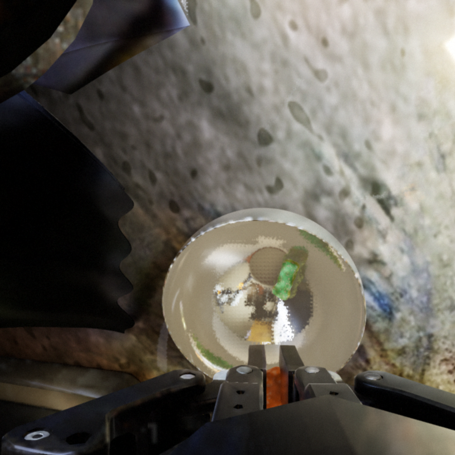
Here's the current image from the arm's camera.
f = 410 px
### How far forward, along the gripper's axis, is the green gummy candy at (287, 277) from the tips of the jaws? Use centimeters. Return JSON.
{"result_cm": 11.1}

### Could you work out how far sideways the hand has to go to line up with the green gummy candy at (287, 277)? Use centimeters. Return JSON. Positive means left.
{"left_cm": -1.7}

### how much up/down does the arm need to go, in the gripper's frame, to face the green gummy candy at (287, 277) straight on
Use centimeters. Return JSON. Positive means up.
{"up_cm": 2.7}

